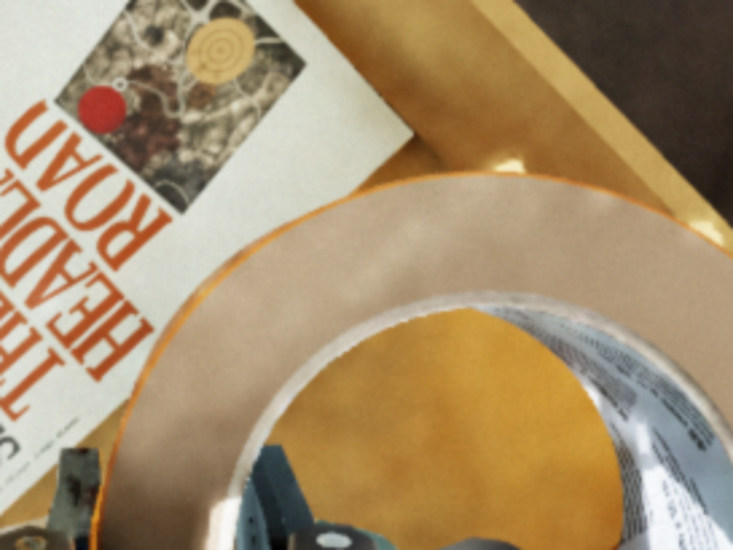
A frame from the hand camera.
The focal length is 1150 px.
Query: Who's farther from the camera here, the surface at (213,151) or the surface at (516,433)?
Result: The surface at (516,433).
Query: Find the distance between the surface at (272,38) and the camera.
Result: Approximately 12.7 in.
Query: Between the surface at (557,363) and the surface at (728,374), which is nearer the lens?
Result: The surface at (728,374).
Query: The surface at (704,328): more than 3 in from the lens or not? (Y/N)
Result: Y.
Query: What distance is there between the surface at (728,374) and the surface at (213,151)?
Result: Approximately 6.8 in.
